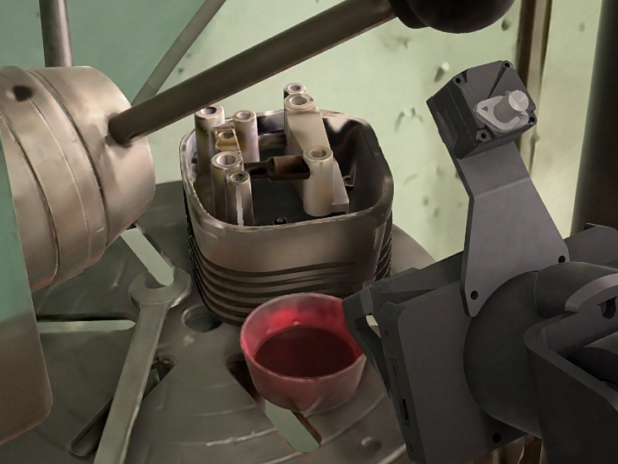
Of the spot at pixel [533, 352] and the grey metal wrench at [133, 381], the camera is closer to the spot at pixel [533, 352].
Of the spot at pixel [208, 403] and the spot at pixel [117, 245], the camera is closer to the spot at pixel [208, 403].
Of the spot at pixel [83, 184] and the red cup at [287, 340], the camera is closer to the spot at pixel [83, 184].
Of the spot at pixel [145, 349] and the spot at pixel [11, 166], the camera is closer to the spot at pixel [11, 166].
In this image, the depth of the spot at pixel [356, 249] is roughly 61 cm.
